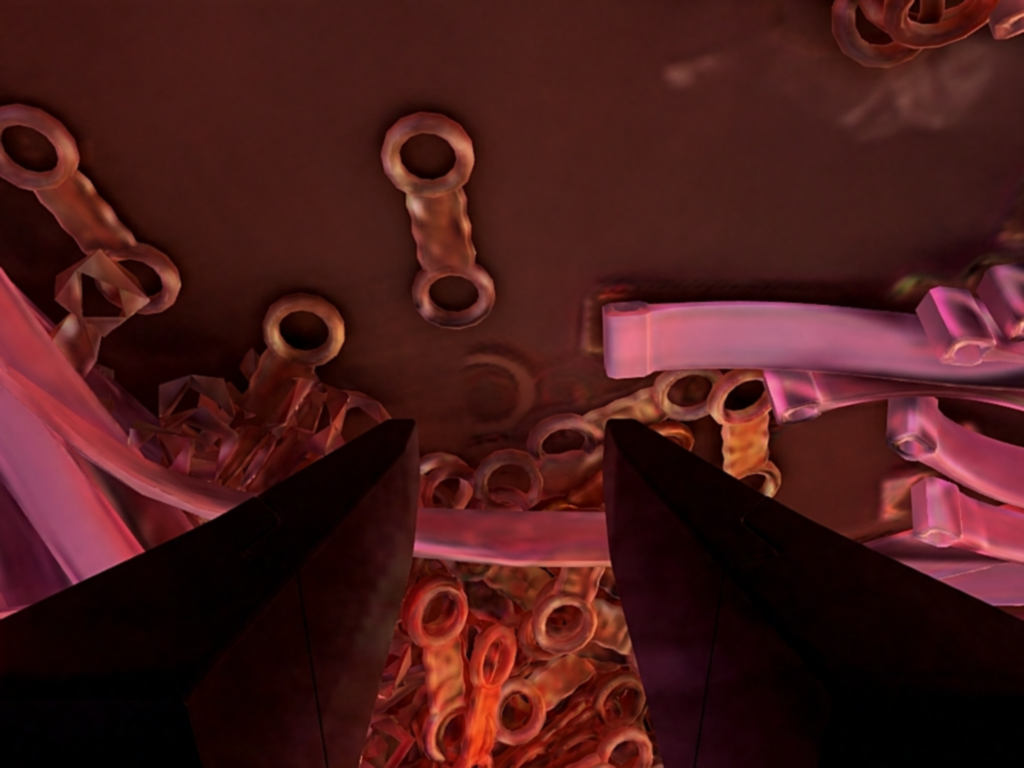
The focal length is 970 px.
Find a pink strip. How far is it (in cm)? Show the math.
Position in the image: (880, 342)
Edges: (812, 371), (814, 304)
Apparent size = √((814 - 812)² + (371 - 304)²) = 67 px
Real size ≈ 1.7 cm
Distance from the camera = focal length × real size / apparent size = 970 × 1.7 / 67 = 24.6 cm
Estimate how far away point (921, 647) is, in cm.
6.6
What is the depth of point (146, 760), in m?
0.063
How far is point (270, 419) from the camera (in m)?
0.259
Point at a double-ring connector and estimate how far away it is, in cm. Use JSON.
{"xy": [447, 205], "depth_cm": 22.5}
